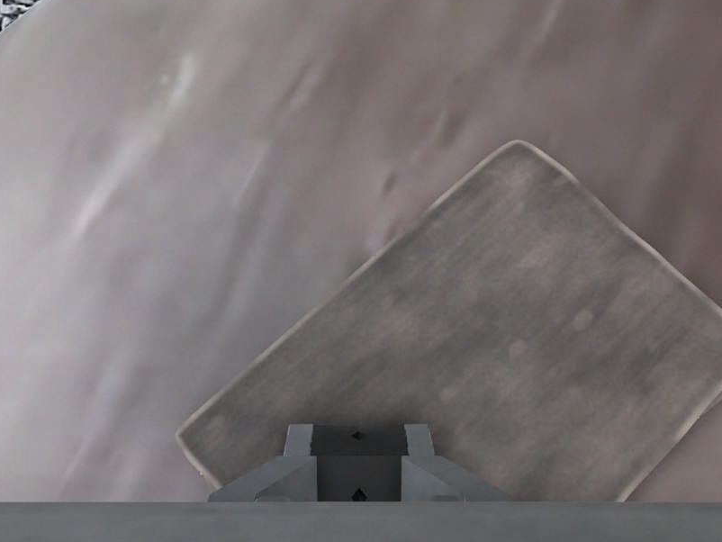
* **depth reading for pixel column 518, row 500:** 169 millimeters
* **pixel column 112, row 267 distance from lens:** 193 millimeters
* **depth reading for pixel column 44, row 345:** 188 millimeters
* **camera-to-pixel column 71, row 185 distance:** 202 millimeters
* **measured depth of pixel column 705, row 422:** 176 millimeters
* **pixel column 71, row 185 to pixel column 705, row 422 dist:** 162 millimeters
